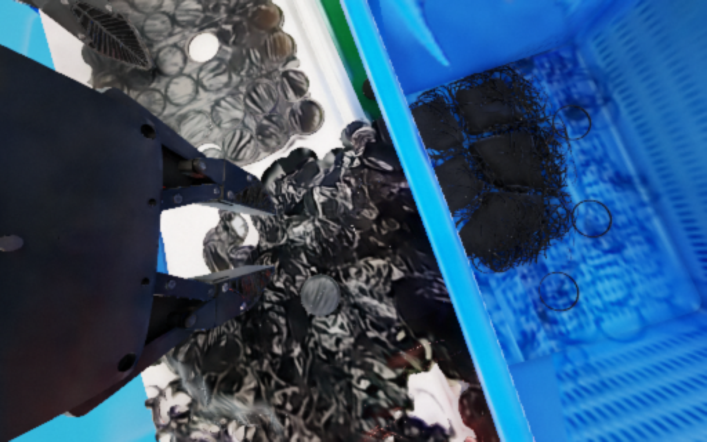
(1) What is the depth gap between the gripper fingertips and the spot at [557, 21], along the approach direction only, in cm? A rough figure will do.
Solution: About 2 cm, forward only.
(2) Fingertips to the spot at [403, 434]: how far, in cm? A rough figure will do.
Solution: 22 cm.
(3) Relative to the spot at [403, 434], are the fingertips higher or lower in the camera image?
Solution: In the camera image, the fingertips appear higher than the spot at [403, 434].
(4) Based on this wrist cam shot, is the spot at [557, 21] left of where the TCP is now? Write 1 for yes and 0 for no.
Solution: 0
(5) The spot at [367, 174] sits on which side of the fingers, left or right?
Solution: Hmm, right.
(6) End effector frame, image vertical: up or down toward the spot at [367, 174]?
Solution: Needs to go up.
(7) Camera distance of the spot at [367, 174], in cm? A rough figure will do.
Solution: Estimated at 22 cm.
